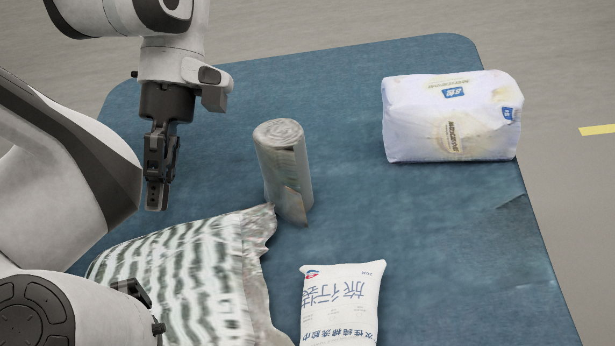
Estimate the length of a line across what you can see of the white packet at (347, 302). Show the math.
Real size: about 8.8 cm
Edges: (302, 302), (377, 302)
Size in the image = 377 - 302 = 75 px
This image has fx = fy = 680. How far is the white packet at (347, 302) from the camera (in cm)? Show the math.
Depth = focal length * real size / size in the image = 680 * 8.8 / 75 = 79.8 cm
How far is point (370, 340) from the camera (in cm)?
73.9
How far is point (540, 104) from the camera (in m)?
2.266
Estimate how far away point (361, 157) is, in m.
1.035
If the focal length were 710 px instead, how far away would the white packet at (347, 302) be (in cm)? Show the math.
Depth = focal length * real size / size in the image = 710 * 8.8 / 75 = 83.3 cm
